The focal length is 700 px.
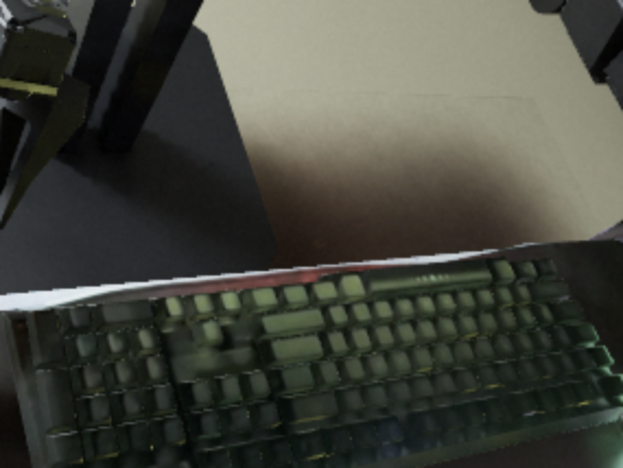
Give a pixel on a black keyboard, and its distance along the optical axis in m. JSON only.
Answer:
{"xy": [204, 416], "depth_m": 0.402}

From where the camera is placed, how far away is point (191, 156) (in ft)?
4.010

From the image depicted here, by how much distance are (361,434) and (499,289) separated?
19.5cm

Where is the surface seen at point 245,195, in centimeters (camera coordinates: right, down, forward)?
(-12.3, -6.6, 124.1)

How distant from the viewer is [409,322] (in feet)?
1.708

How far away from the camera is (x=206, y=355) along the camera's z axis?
43.6cm

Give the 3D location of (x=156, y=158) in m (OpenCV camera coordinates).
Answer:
(-0.272, -0.129, 1.181)

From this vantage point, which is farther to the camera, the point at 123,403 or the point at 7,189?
the point at 123,403

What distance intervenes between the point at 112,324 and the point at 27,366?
0.185ft

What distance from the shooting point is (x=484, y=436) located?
510 millimetres

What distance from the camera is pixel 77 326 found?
0.392m

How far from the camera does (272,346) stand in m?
0.451

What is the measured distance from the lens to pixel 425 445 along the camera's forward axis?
481 millimetres

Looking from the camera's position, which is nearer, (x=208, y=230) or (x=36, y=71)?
(x=36, y=71)

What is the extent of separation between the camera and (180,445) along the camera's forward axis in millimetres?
395

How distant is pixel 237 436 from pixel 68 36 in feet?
0.883

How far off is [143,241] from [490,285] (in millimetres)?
640
